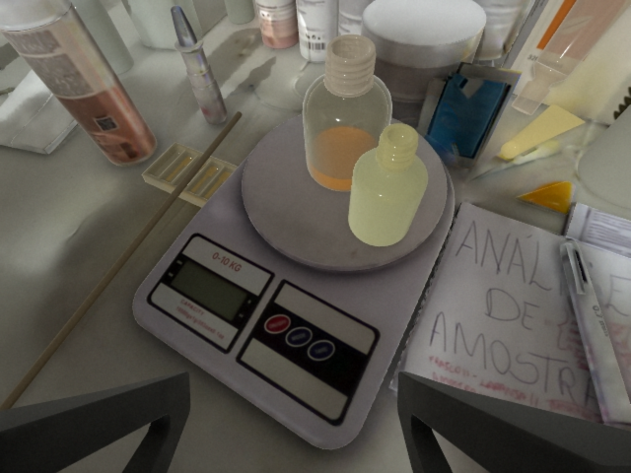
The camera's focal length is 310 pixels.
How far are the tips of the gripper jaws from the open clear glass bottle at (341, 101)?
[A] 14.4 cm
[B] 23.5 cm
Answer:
[A] 14.4 cm
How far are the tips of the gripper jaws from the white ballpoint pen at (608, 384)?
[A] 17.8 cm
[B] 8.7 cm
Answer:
[A] 17.8 cm
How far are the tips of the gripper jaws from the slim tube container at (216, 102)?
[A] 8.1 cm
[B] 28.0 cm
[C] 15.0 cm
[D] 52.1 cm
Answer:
[B] 28.0 cm
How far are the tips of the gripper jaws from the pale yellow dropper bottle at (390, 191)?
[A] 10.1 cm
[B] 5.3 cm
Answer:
[A] 10.1 cm
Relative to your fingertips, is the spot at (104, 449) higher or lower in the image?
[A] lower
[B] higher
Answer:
[A] lower
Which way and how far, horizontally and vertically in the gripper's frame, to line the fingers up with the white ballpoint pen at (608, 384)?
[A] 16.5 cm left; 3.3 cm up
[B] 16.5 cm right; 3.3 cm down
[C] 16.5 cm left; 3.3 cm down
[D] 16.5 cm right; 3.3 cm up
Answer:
[B] 16.5 cm right; 3.3 cm down
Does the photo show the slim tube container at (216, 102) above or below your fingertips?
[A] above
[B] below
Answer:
[A] above
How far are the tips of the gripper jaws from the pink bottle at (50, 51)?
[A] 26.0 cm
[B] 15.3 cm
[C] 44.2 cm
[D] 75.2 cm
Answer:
[A] 26.0 cm
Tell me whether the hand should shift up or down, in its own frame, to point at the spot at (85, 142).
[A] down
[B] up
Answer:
[B] up
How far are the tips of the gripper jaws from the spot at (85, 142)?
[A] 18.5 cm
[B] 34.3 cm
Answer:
[B] 34.3 cm
